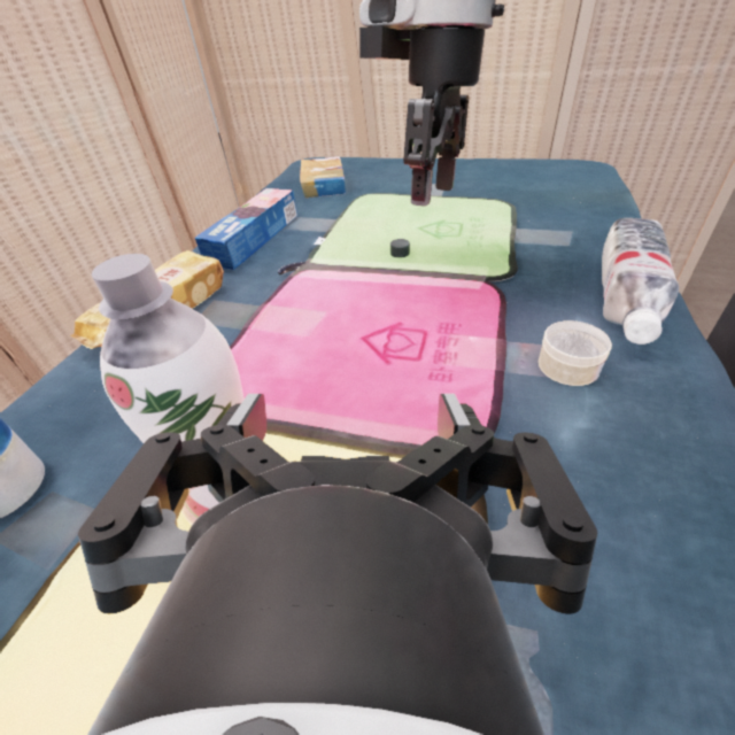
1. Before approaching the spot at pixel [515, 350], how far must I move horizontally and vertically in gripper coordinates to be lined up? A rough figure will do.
right: 17 cm, then down: 4 cm
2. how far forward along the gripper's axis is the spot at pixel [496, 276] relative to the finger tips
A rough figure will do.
38 cm
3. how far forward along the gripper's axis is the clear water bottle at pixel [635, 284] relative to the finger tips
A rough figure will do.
25 cm
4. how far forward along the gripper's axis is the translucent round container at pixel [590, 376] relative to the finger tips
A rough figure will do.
18 cm
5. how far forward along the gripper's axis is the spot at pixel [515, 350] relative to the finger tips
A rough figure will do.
24 cm
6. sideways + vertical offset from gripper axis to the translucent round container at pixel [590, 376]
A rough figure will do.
right: 22 cm, then down: 5 cm
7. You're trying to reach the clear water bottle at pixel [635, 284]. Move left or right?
right
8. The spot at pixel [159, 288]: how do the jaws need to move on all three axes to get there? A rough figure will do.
left: 9 cm, then up: 6 cm, then forward: 1 cm
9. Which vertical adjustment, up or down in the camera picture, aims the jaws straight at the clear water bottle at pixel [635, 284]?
up
